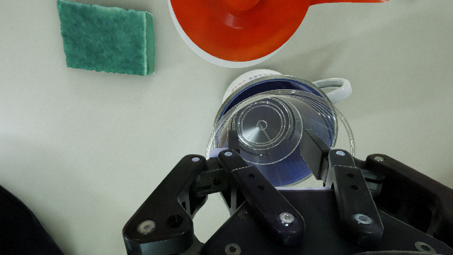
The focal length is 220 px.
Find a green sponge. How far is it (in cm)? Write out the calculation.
Position in the image: (105, 44)
Edge pixels: (101, 71), (109, 7)
Apparent span = sqrt((109 - 101)**2 + (71 - 7)**2) = 64 px
Real span ~ 6.0 cm
Depth = focal length * real span / apparent span = 220 * 6.0 / 64 = 20.6 cm
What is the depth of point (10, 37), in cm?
22.7
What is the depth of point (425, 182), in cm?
9.8
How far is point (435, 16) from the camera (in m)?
0.217
